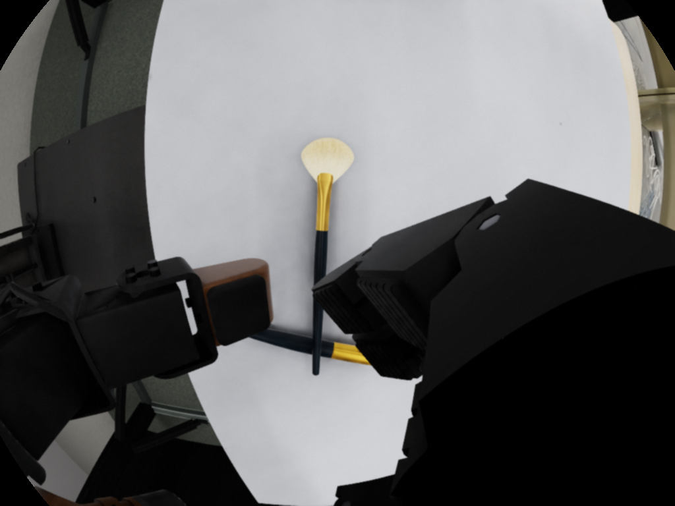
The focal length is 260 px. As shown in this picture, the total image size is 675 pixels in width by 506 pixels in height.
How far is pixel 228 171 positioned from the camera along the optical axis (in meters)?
0.156

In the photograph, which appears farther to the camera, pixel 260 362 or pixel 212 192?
pixel 260 362

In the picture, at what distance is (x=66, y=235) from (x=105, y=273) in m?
0.150

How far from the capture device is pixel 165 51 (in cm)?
12.5

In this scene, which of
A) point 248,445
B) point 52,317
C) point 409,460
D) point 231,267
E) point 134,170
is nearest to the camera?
point 409,460

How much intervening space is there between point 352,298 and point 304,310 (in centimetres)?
10.9

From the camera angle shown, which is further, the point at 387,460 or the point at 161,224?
the point at 387,460

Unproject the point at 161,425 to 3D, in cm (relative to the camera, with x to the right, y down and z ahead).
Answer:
(-104.3, 102.0, 108.1)

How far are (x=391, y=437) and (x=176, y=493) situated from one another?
1440mm

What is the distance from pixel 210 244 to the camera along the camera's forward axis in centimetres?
16.9

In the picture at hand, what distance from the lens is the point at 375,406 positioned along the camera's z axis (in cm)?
22.2

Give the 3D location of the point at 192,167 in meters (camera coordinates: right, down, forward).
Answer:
(-0.098, -0.058, 0.153)

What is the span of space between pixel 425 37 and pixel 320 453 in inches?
16.03

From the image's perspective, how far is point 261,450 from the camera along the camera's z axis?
240mm

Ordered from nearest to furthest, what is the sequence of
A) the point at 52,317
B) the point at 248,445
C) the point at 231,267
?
the point at 52,317 < the point at 231,267 < the point at 248,445

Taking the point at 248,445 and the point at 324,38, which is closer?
the point at 324,38

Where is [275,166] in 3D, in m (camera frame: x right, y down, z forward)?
(-0.039, -0.055, 0.158)

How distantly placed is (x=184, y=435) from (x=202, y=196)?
1662 millimetres

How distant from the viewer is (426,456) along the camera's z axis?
1.5cm

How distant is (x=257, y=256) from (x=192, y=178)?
71 millimetres

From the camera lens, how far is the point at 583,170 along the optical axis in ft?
0.547

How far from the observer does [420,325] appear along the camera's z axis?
4.4 centimetres

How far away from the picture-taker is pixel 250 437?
231mm
